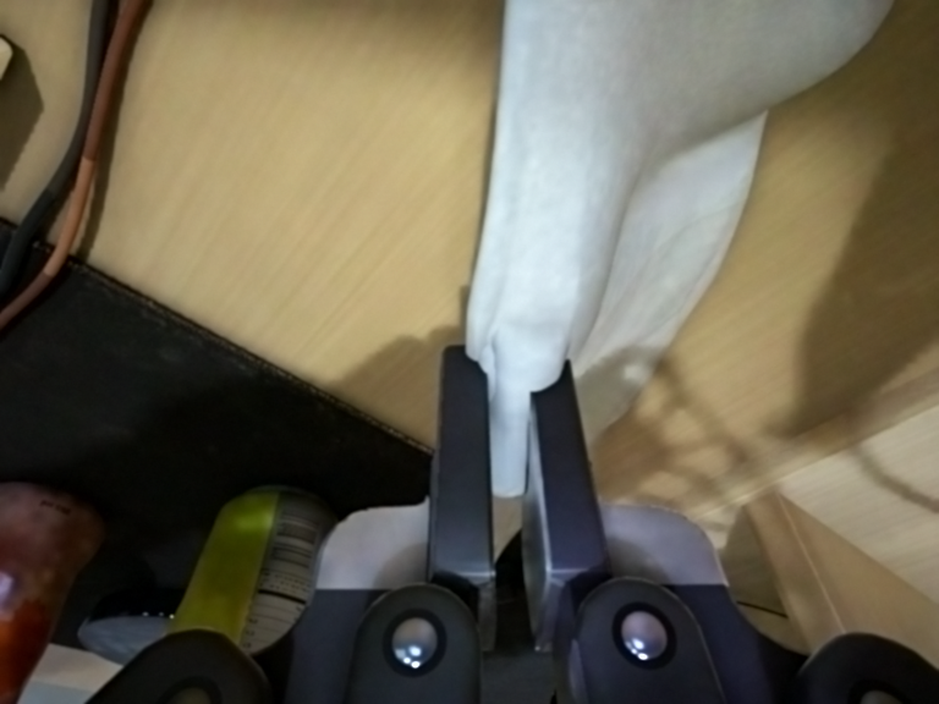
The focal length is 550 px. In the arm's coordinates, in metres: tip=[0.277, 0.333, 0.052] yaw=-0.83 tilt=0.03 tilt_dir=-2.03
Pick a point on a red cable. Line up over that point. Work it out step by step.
Red cable: pixel (125, 33)
Where the gripper would land: (483, 133)
Gap right in the image ≈ -0.095 m
Gap up in the image ≈ 0.028 m
Image right, in the arm's axes = (cos(yaw), sin(yaw)) = (cos(-0.83), sin(-0.83)) = (0.675, -0.738)
Image up, in the arm's axes = (-sin(yaw), cos(yaw)) = (0.738, 0.675)
Move = gap right × image right + gap up × image up = -0.095 × (0.675, -0.738) + 0.028 × (0.738, 0.675) = (-0.043, 0.089) m
Target = tip + move = (0.277, 0.333) + (-0.043, 0.089) = (0.234, 0.422) m
Distance to move = √((-0.043)² + 0.089²) = 0.099 m
Lined up to begin with (within 0.02 m)? 0.099 ≥ 0.02, so no
